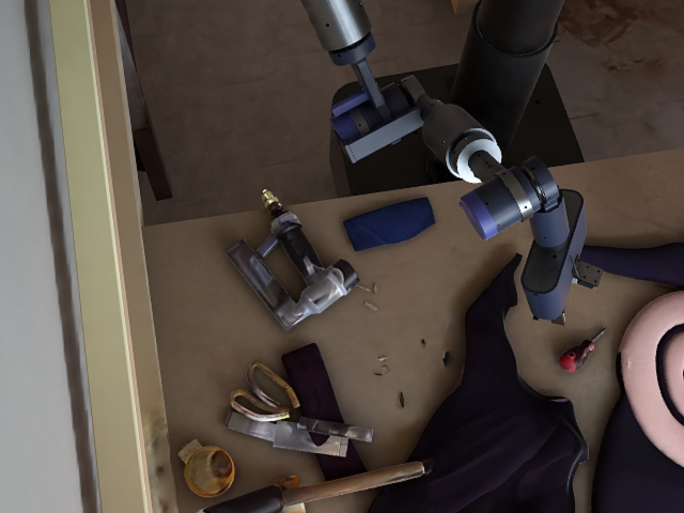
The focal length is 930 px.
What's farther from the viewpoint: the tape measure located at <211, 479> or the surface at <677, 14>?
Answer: The surface at <677, 14>.
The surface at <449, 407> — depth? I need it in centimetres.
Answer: Approximately 140 cm.
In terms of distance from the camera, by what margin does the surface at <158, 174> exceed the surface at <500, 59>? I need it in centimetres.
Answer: Approximately 79 cm.
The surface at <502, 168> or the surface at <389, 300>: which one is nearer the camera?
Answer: The surface at <502, 168>.
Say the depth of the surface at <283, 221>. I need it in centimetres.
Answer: Approximately 148 cm.
